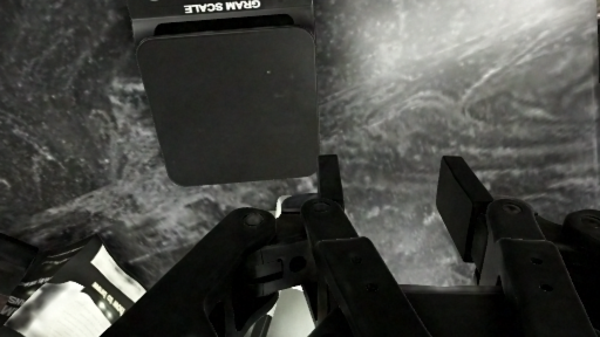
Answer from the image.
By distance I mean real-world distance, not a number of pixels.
Find the distance between point (77, 281) and point (163, 287). A rough figure will do. -> 14 in
camera to point (87, 282) distance pls
A rough figure will do. -> 16 in
Find the distance between point (77, 281) and the camera. A rough figure will do. -> 16 in
